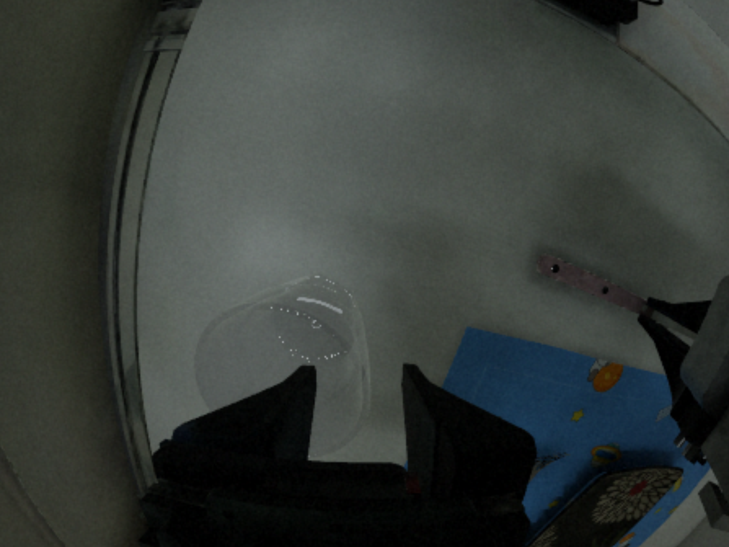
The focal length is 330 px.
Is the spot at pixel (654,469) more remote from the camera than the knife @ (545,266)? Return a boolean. True
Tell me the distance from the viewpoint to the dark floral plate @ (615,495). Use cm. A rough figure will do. 24 centimetres.
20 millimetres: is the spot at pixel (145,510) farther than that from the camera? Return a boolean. True
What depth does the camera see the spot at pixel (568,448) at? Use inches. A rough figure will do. 9 inches.
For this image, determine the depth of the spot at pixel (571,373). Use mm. 217 millimetres.
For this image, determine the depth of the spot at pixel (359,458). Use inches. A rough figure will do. 10 inches.
